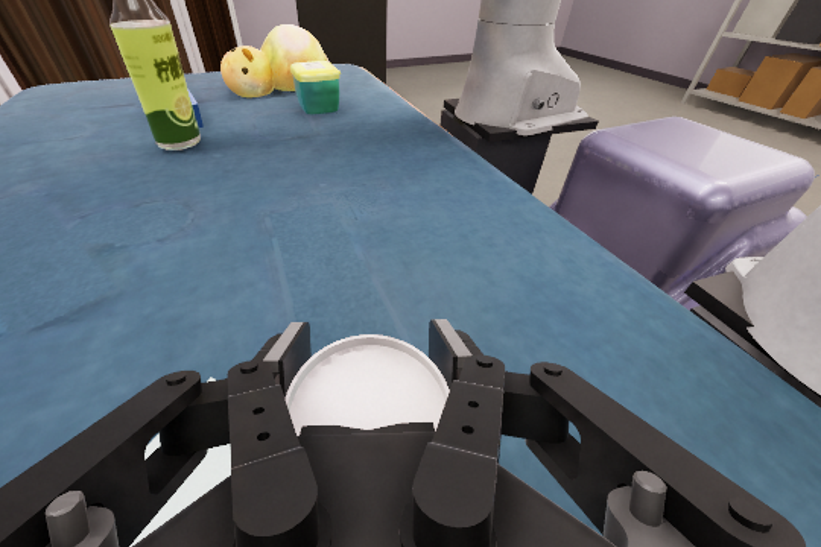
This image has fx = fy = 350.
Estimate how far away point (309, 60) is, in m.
0.677
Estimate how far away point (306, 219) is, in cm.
37.3
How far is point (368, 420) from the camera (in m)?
0.111
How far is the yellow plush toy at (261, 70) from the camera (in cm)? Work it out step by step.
True size ≈ 19.4 cm
Edge pixels: (228, 88), (317, 41)
Size in the image = sqrt((317 - 228)^2 + (88 - 41)^2) = 101 px
Distance = focal length * true size / size in the image = 350 * 19.4 / 101 = 67.2 cm
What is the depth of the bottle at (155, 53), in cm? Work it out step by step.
True size ≈ 6.2 cm
Edge pixels: (126, 65), (176, 46)
Size in the image = sqrt((176 - 126)^2 + (65 - 46)^2) = 53 px
Distance = focal length * true size / size in the image = 350 * 6.2 / 53 = 40.9 cm
